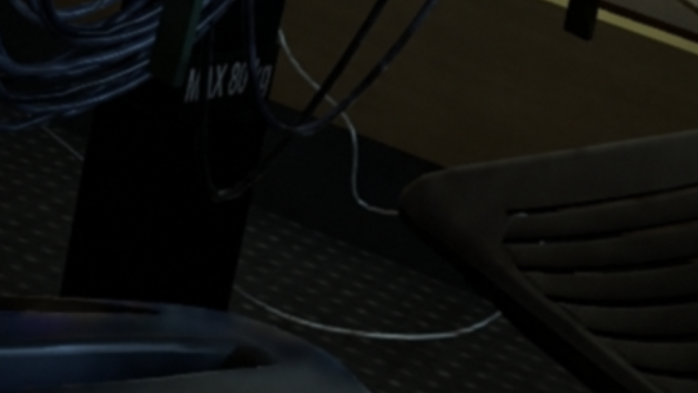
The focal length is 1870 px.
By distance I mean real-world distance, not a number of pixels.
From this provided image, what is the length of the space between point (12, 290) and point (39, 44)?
16.25 inches

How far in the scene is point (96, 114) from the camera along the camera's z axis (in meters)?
0.89

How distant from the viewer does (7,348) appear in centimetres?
31.7

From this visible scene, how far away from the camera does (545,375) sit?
5.757 ft

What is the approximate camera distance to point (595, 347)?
0.71 m

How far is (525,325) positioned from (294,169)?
1.19m

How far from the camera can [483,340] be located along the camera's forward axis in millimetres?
1794

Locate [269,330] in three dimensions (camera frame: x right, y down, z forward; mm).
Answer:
(-15, 25, 354)

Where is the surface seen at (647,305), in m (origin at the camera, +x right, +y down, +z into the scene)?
(0.139, 0.051, 0.866)

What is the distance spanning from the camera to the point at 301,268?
1.85m

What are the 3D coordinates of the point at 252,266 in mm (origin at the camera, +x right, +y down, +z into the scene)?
(-93, 68, 1833)

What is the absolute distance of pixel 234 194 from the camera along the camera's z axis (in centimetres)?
84.7

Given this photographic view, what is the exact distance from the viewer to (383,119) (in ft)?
6.12

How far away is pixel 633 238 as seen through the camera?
856 millimetres
